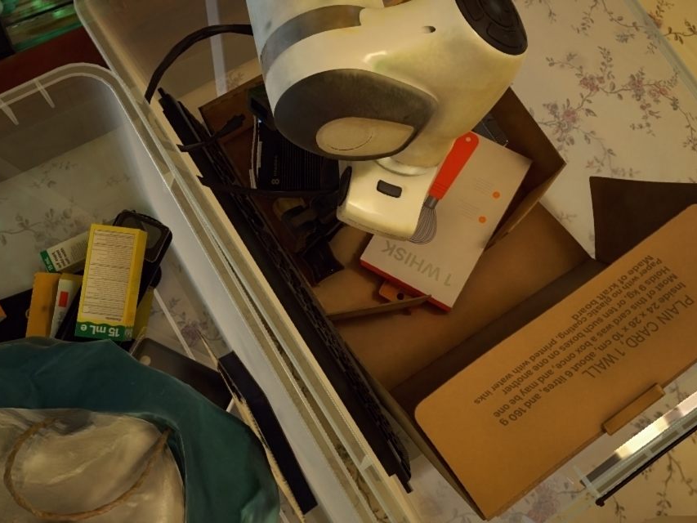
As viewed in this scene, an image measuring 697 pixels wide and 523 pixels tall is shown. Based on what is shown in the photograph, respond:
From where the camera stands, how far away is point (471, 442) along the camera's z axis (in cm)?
48.0

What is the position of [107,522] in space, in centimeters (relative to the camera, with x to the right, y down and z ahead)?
(-13.9, 15.0, 38.6)

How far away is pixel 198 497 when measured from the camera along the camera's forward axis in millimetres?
447

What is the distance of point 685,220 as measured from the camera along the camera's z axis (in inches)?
19.69

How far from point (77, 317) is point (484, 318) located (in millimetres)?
415

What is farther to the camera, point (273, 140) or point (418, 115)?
point (273, 140)

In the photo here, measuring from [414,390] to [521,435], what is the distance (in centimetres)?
20.0

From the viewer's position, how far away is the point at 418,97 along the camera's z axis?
443 mm

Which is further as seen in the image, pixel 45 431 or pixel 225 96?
pixel 225 96

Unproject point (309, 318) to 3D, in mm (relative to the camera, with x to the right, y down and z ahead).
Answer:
(-36, 52, 614)

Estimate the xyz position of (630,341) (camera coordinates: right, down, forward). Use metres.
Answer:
(0.209, 0.059, 0.497)

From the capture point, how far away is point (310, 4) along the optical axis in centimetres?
43.1

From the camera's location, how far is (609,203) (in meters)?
0.67

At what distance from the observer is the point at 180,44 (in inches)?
19.46

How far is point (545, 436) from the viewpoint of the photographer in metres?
0.49

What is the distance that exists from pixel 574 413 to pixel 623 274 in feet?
0.36

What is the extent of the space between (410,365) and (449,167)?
0.726 ft

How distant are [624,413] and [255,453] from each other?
11.04 inches

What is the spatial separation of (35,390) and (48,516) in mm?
164

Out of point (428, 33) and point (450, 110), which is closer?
point (428, 33)

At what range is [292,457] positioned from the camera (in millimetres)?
580

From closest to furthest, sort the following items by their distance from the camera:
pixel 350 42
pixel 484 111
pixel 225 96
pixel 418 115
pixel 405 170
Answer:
pixel 350 42, pixel 418 115, pixel 484 111, pixel 405 170, pixel 225 96

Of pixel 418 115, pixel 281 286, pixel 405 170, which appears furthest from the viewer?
pixel 281 286
